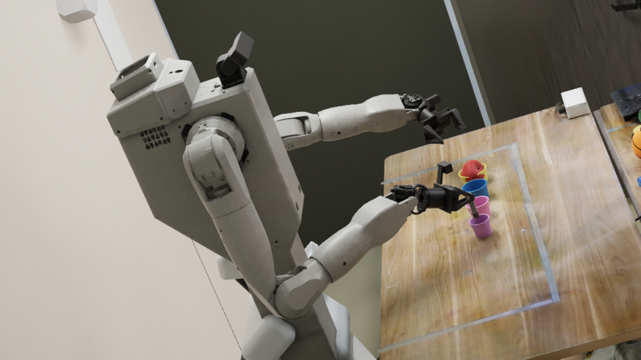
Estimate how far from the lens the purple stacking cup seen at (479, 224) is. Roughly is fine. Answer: Measured from the camera, the purple stacking cup seen at (479, 224) is 3.5 metres away.
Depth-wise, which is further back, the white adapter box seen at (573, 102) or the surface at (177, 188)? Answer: Of the white adapter box seen at (573, 102) and the surface at (177, 188), the camera is farther from the white adapter box seen at (573, 102).
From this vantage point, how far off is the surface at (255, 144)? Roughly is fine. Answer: Along the camera's viewing axis, the surface at (255, 144) is 3.3 metres out.
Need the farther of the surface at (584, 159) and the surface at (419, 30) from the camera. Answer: When the surface at (584, 159) and the surface at (419, 30) are compared by camera distance, the farther is the surface at (419, 30).
